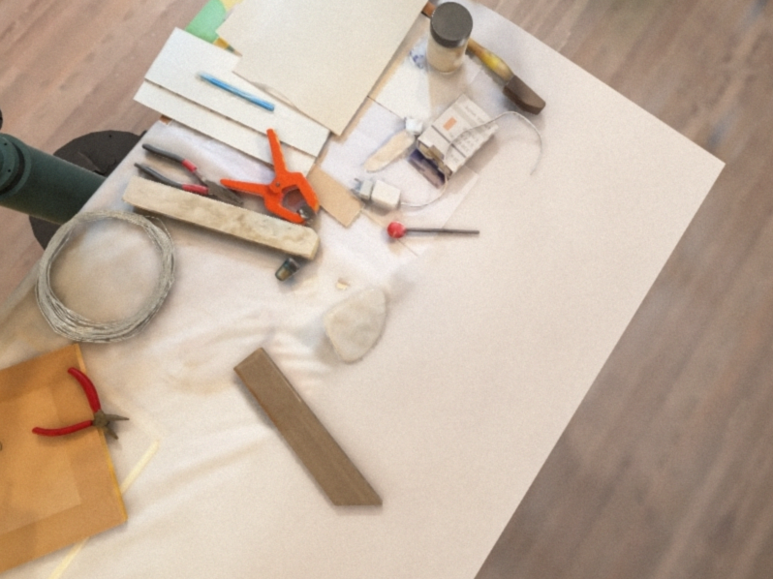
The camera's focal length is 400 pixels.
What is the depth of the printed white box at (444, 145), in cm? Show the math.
Actual size ≈ 14.2 cm
Edge pixels: (420, 173), (478, 107)
Size in the image = √((478 − 420)² + (173 − 107)²) = 88 px
Distance from the camera = focal length × actual size / size in the image = 400 × 14.2 / 88 = 64.5 cm
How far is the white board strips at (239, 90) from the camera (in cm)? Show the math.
Actual size ≈ 31.4 cm
Edge pixels: (159, 52), (329, 133)
Size in the image = √((329 − 159)² + (133 − 52)²) = 188 px
Distance from the camera = focal length × actual size / size in the image = 400 × 31.4 / 188 = 66.8 cm
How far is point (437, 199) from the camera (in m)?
0.658
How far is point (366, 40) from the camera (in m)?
0.672
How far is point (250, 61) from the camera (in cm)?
66.6
